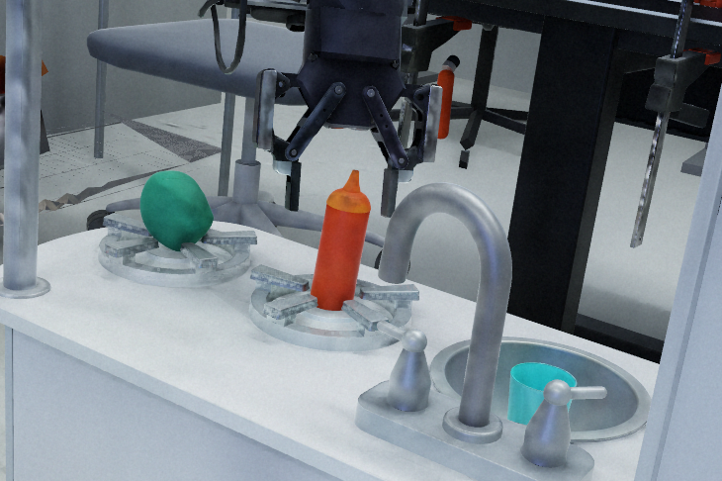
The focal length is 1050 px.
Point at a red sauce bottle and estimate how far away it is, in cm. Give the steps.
Position in the image: (343, 265)
Opposite edges: (329, 310), (347, 212)
Apparent size = √((347 − 329)² + (310 − 212)²) = 100 px
Actual size ≈ 8.2 cm
Depth = focal length × actual size ÷ apparent size = 1050 × 8.2 ÷ 100 = 86.1 cm
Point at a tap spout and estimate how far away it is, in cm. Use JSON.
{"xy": [491, 311], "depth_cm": 63.0}
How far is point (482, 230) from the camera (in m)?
0.623
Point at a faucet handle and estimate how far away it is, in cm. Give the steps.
Position in the image: (415, 380)
Opposite edges: (401, 328), (412, 411)
Apparent size = √((412 − 401)² + (411 − 328)²) = 84 px
Actual size ≈ 5.4 cm
Depth = focal length × actual size ÷ apparent size = 1050 × 5.4 ÷ 84 = 67.5 cm
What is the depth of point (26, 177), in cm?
78.6
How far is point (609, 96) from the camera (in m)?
1.062
